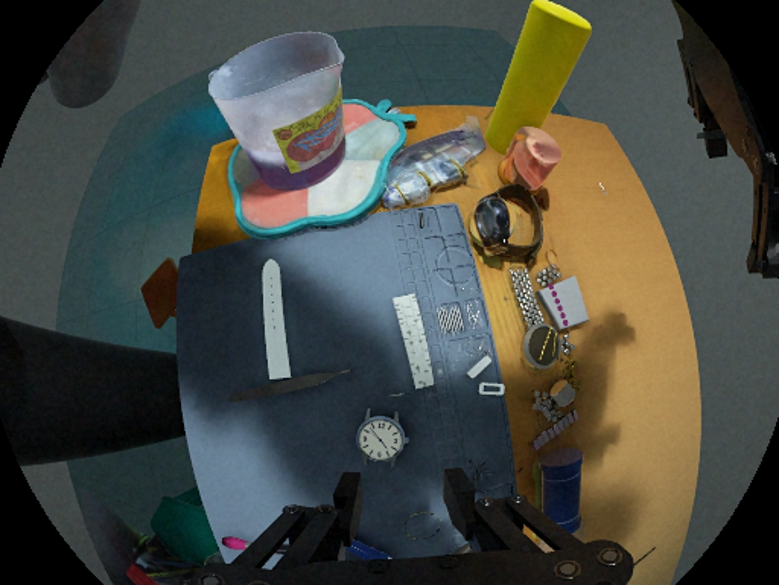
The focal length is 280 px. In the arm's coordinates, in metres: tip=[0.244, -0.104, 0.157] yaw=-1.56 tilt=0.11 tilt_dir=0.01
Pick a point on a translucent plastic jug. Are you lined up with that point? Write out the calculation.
Translucent plastic jug: at (298, 83)
Spot straight below the gripper: (397, 435)
Gap right in the picture ≈ -0.063 m
Gap up in the picture ≈ 0.216 m
Picture right, in the arm's axes = (cos(yaw), sin(yaw)) = (cos(-1.56), sin(-1.56)) = (0.011, -1.000)
Picture up, in the arm's axes = (-sin(yaw), cos(yaw)) = (1.000, 0.011)
Move = gap right × picture right + gap up × picture up = -0.063 × (0.011, -1.000) + 0.216 × (1.000, 0.011) = (0.215, 0.065) m
New position = tip + move = (0.244, -0.104) + (0.215, 0.065) = (0.459, -0.039) m
Distance to move = √(0.215² + 0.065²) = 0.225 m
Lined up (within 0.02 m)? 0.225 ≥ 0.02, so no
